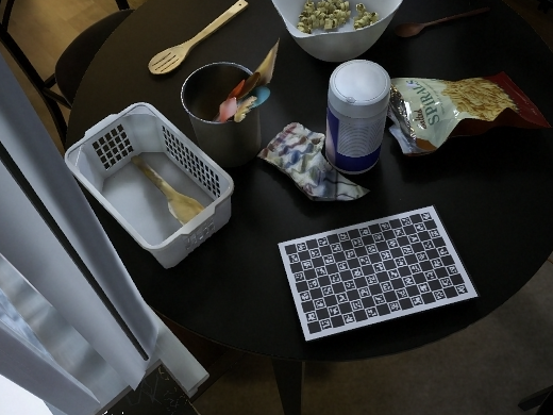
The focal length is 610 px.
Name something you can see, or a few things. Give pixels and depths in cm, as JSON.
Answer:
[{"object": "crumpled patterned sheet", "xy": [298, 156], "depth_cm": 119.6}, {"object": "white plastic basket", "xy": [143, 197], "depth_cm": 118.1}, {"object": "brown wooden spoon", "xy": [413, 28], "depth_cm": 137.1}]

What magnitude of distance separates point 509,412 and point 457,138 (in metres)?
0.883

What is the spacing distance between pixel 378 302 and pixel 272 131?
42.8cm

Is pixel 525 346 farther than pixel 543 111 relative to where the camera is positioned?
Yes

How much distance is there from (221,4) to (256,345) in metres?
0.835

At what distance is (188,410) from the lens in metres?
1.146

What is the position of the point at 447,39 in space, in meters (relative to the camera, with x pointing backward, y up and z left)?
(-1.355, 0.376, -0.384)

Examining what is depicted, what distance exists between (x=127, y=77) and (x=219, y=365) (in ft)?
2.872

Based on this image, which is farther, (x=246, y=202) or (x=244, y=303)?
(x=246, y=202)

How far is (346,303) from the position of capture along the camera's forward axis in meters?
1.031

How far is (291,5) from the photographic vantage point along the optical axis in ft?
4.408

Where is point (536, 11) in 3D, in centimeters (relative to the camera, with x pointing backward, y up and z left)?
(-245.5, 80.1, -106.1)

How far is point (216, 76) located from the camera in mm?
1160

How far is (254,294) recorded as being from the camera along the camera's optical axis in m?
1.073

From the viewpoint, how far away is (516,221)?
1120 millimetres

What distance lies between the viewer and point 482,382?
1.715 meters

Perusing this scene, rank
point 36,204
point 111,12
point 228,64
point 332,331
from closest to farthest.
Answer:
point 36,204
point 332,331
point 228,64
point 111,12

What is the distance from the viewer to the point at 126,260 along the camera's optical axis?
1119 mm
